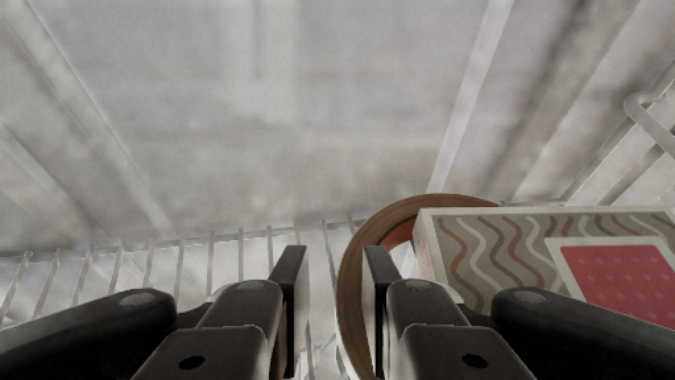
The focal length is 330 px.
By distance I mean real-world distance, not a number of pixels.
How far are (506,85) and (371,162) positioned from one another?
0.061 m

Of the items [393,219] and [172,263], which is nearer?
[393,219]

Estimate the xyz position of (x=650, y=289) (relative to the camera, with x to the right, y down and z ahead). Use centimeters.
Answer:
(9.7, 3.1, 10.2)

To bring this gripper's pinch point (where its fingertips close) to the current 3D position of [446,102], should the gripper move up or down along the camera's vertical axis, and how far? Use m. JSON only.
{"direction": "up", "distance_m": 0.061}

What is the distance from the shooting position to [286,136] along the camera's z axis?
127mm

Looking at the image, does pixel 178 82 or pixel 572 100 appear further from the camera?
pixel 572 100

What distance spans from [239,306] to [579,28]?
0.137 metres

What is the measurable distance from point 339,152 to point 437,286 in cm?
8.3

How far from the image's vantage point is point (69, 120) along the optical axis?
4.54 inches

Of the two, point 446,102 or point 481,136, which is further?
point 481,136

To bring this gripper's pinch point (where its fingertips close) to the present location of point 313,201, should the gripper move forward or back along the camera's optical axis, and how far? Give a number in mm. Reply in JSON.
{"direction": "forward", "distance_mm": 50}

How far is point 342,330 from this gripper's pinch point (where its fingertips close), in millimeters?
19

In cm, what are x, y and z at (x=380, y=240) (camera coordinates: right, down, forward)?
(1.7, 2.0, 13.2)

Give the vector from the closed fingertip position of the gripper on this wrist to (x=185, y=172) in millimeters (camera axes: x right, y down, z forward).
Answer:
(-61, -35, 25)

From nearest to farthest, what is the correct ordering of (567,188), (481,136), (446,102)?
(446,102) → (481,136) → (567,188)

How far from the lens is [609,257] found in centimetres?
10.9

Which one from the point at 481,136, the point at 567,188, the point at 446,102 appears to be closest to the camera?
the point at 446,102

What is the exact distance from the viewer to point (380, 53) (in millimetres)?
107

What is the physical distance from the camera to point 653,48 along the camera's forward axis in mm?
116

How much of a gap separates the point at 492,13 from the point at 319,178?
0.087 metres

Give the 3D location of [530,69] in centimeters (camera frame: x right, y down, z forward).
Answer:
(7.4, -4.6, 12.6)

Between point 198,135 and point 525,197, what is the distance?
6.40 inches

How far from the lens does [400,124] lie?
0.130 meters

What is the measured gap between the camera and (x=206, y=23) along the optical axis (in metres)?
0.093

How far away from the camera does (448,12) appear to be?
10.0 cm

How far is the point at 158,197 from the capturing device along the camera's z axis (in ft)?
0.467
